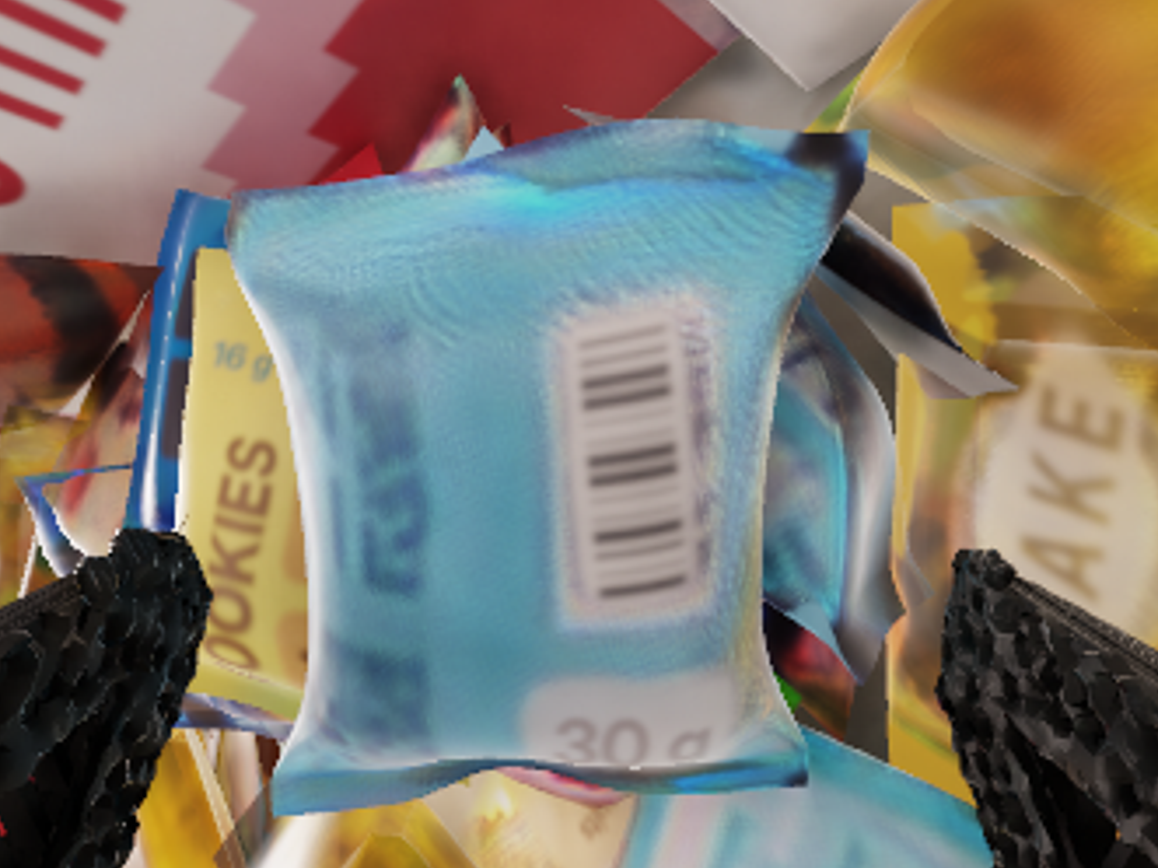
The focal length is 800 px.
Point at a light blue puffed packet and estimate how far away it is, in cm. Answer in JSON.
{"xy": [613, 481], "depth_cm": 9.4}
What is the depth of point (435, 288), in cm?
9.8
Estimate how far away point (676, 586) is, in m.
0.097
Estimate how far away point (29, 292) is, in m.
0.183
